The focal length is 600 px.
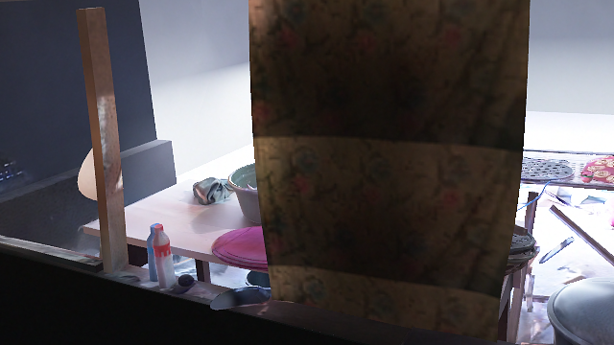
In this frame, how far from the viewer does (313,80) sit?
5.753 ft

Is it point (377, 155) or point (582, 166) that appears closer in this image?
point (377, 155)

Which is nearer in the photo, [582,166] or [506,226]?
[506,226]

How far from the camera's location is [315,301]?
6.604 ft

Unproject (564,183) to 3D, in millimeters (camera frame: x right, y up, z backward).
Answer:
(1184, -51, -2769)

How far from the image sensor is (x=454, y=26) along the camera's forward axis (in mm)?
1521

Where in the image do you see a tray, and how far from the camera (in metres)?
(535, 165), 3.056 metres

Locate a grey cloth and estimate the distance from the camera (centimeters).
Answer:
(215, 191), 278.4 centimeters

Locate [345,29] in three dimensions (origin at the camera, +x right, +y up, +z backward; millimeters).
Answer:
(107, 394, -1656)

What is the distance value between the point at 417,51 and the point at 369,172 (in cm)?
39.0

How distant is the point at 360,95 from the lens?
172.1cm

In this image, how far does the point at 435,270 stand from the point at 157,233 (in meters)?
0.971

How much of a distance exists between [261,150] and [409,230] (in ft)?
1.664

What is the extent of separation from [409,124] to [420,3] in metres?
0.330

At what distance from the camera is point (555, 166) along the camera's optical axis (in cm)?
302.6

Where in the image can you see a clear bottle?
[166, 276]

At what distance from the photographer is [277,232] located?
6.434 ft

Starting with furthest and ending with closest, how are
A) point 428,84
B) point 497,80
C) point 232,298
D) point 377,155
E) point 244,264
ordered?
point 244,264
point 232,298
point 377,155
point 428,84
point 497,80

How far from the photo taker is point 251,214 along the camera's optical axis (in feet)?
8.238

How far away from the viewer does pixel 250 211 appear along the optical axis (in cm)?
250.5
